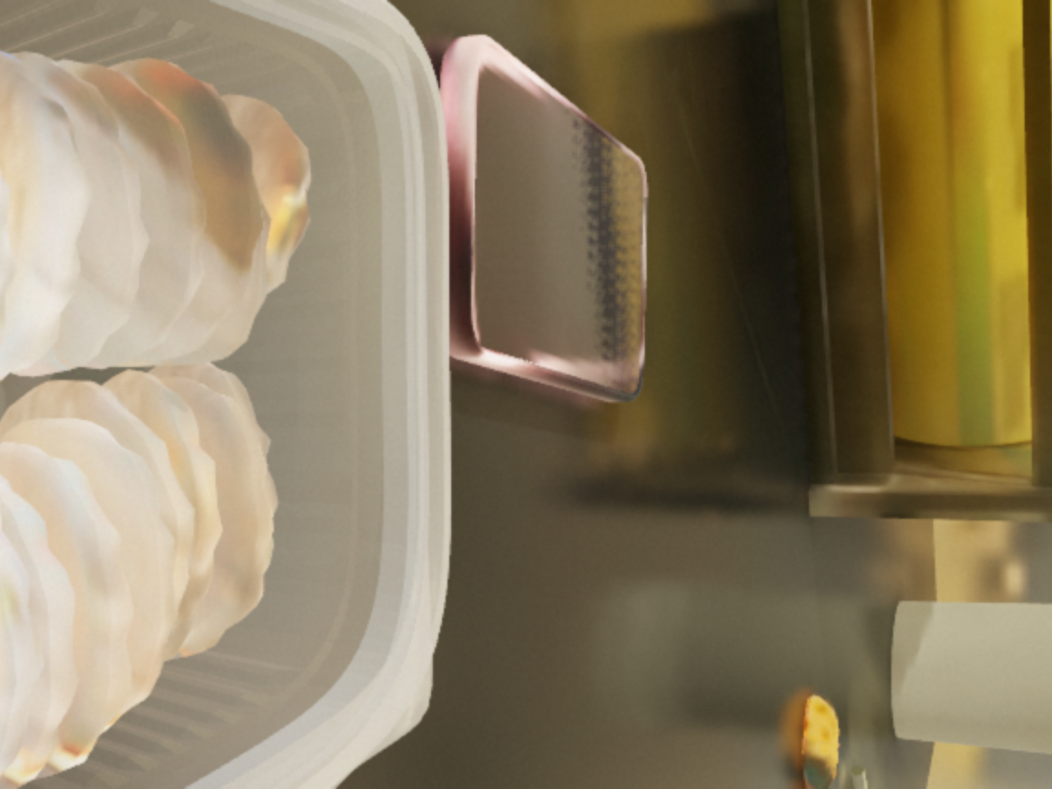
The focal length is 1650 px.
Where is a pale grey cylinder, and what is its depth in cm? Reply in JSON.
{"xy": [1032, 662], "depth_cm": 114.6}
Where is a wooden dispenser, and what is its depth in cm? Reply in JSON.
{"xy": [852, 212], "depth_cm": 83.2}
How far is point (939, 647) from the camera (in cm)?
117.4
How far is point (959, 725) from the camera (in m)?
1.17
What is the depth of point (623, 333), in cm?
51.8
